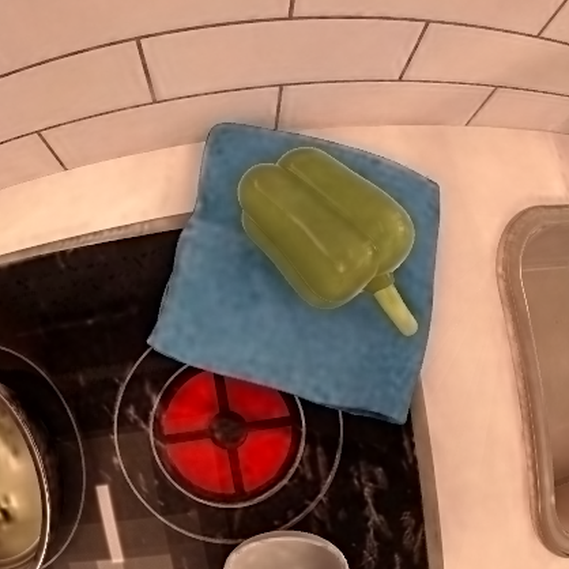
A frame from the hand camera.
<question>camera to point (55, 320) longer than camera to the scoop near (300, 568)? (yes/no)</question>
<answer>Yes.</answer>
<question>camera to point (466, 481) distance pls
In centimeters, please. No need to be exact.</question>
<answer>17</answer>
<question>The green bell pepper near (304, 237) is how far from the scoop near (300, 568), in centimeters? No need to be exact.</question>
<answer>11</answer>
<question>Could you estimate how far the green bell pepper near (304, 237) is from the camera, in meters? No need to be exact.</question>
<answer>0.14</answer>
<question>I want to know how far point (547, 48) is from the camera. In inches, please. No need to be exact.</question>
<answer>6</answer>
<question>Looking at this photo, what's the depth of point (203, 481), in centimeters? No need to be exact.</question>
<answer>16</answer>
